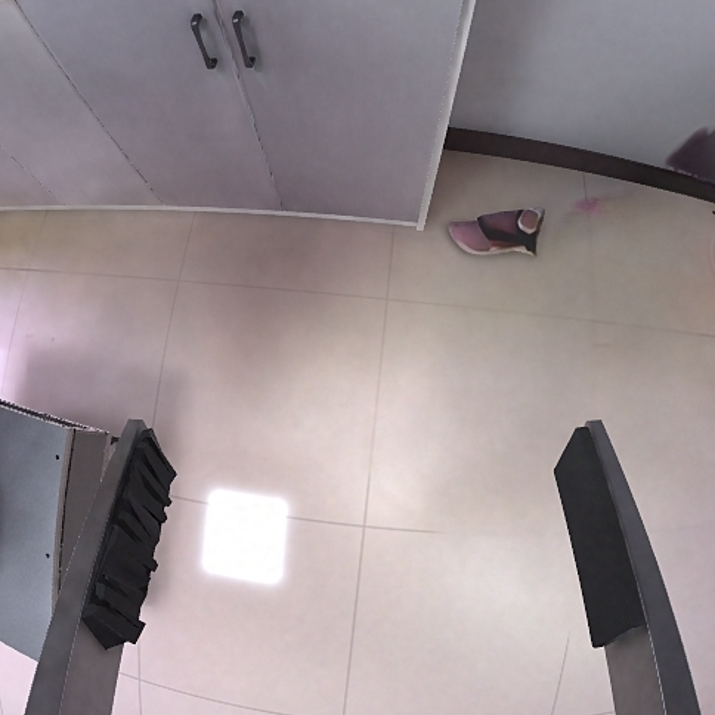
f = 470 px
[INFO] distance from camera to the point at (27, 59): 62 centimeters
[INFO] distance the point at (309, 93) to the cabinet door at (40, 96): 59 centimeters
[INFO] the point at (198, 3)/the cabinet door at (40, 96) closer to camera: the point at (198, 3)
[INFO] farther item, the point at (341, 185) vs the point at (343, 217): the point at (343, 217)
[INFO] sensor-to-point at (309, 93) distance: 75 centimeters
